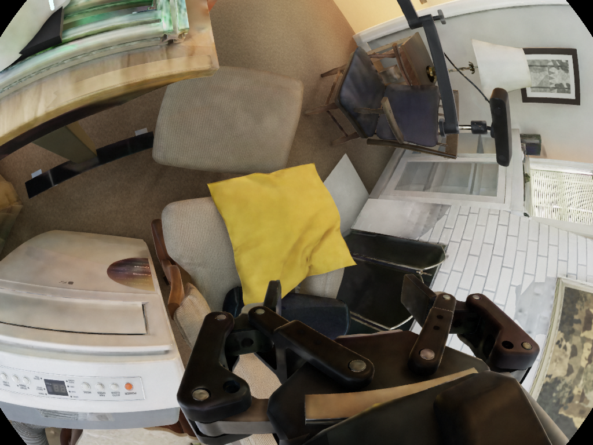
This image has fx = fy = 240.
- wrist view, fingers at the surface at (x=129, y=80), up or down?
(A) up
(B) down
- (A) up
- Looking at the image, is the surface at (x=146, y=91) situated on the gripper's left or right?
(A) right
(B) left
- (B) left
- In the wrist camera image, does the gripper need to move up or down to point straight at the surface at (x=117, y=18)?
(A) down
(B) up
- (B) up
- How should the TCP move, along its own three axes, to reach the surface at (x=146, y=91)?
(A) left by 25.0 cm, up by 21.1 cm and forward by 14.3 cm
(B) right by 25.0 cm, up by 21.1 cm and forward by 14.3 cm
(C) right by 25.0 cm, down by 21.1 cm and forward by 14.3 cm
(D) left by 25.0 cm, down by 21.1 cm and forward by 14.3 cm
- (A) left by 25.0 cm, up by 21.1 cm and forward by 14.3 cm
